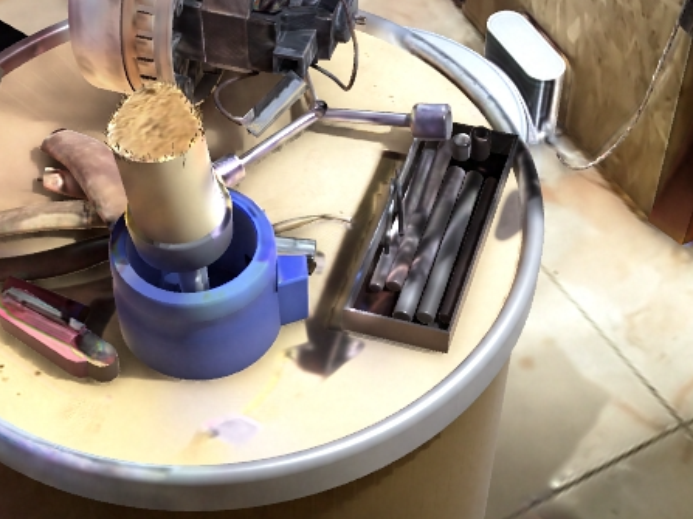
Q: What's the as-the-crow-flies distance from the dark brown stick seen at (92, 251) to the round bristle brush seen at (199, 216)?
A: 11.5 centimeters
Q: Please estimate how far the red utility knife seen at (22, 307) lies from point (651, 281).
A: 95.2 centimeters
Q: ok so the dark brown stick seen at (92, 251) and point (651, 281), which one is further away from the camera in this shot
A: Point (651, 281)
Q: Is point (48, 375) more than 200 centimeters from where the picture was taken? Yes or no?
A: No
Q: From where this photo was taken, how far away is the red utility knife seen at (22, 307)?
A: 81.0 centimeters
